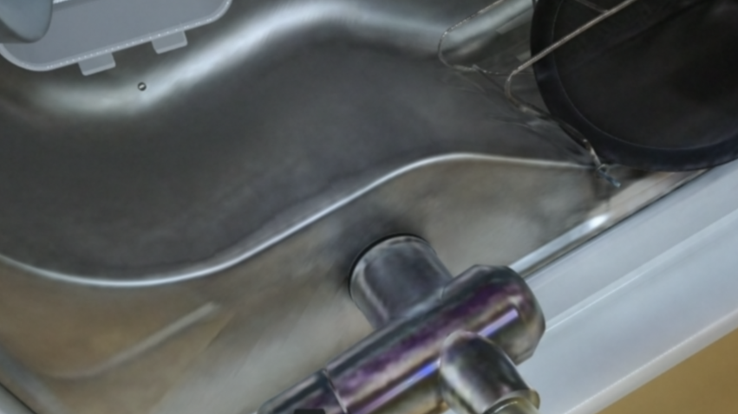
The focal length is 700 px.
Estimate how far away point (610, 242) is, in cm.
43.2
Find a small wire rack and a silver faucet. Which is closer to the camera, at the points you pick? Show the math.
Small wire rack: pixel (537, 113), depth ≈ 41.6 cm
Silver faucet: pixel (425, 345), depth ≈ 31.4 cm
Compare the depths: 31.4 < 41.6
Closer: silver faucet
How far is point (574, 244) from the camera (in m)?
0.427
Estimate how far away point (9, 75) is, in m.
0.411
